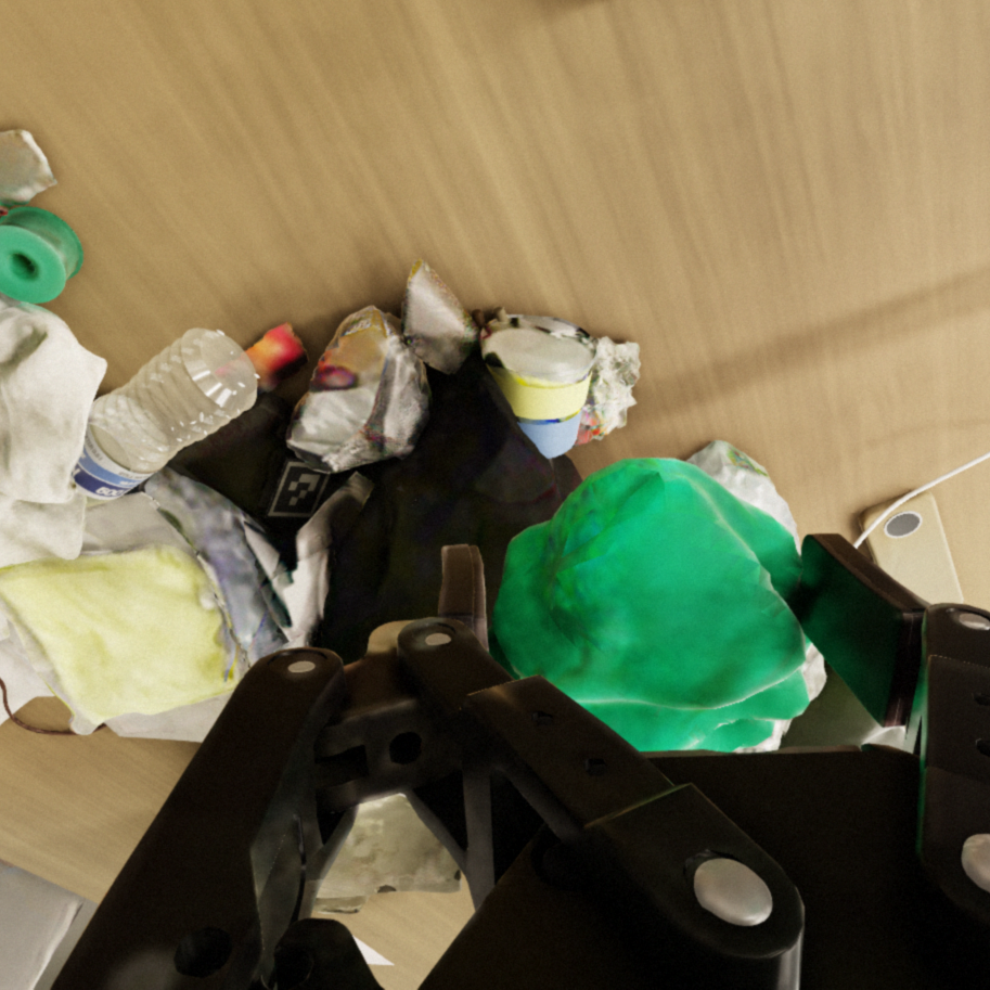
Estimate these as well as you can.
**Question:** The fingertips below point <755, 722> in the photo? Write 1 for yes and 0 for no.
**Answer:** 0

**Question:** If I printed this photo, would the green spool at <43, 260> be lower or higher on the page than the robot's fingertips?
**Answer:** higher

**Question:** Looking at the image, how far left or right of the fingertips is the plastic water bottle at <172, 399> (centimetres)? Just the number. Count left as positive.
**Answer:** 21.8

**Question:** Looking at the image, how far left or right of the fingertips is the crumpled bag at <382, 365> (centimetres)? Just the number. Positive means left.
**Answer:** 9.4

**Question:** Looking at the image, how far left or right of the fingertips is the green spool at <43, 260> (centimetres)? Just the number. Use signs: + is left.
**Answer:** 27.9

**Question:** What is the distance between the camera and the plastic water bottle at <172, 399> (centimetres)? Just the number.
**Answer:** 45.4

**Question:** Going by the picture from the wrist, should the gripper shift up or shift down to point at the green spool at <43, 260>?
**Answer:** up

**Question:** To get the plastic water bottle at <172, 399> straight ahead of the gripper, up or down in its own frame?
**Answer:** down

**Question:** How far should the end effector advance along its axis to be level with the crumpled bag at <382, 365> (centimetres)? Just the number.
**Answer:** 30.7

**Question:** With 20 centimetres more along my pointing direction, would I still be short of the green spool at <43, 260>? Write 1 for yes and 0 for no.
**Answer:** 1

